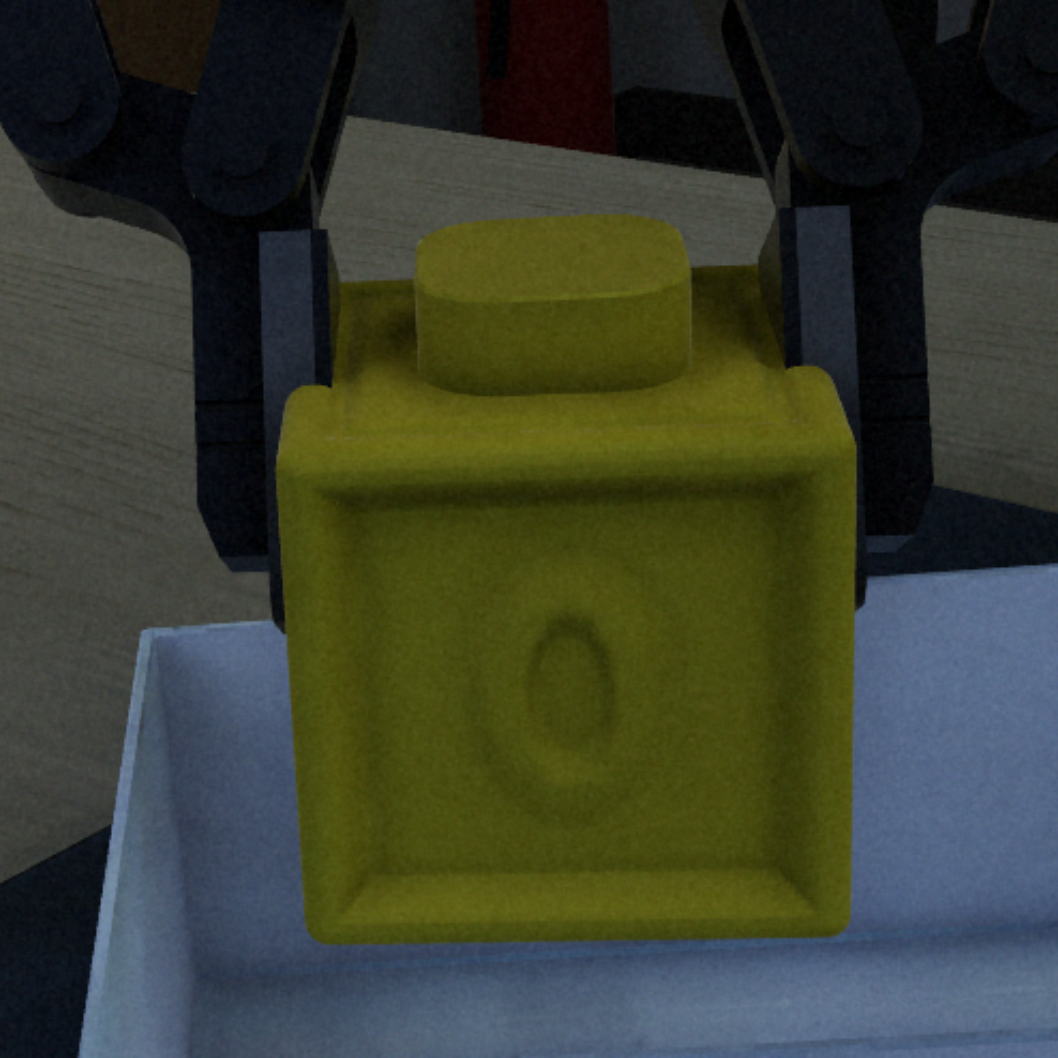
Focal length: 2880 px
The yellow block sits 26 cm from the camera.
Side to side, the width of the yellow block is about 5 cm.
